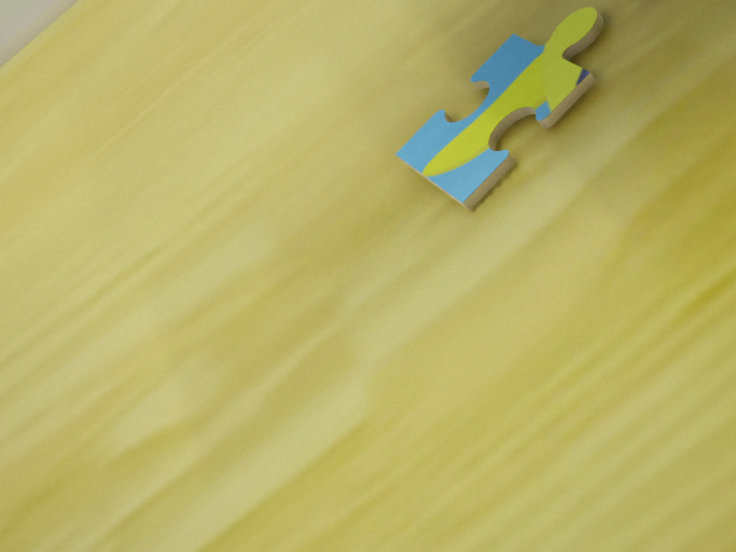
<question>So how far away from us is the point at [483, 248] in this picture in inches? A rough figure will do.</question>
<answer>12 inches</answer>
<question>How distant is the point at [290, 424] from the point at [141, 389] in inches? A rough figure will do.</question>
<answer>2 inches</answer>
<question>Need to know the nearer one: the point at [633, 416] or the point at [141, 389].</question>
<answer>the point at [633, 416]</answer>
<question>Camera-to-point at [290, 424] range in inches? A rough figure will do.</question>
<answer>13 inches</answer>
<question>Based on this photo, what's the distance between the point at [22, 132] and the point at [91, 60] in inches? A rough figure will do.</question>
<answer>1 inch</answer>
<question>Work out which of the point at [91, 60] and the point at [669, 118] is closer to the camera.</question>
<answer>the point at [669, 118]</answer>
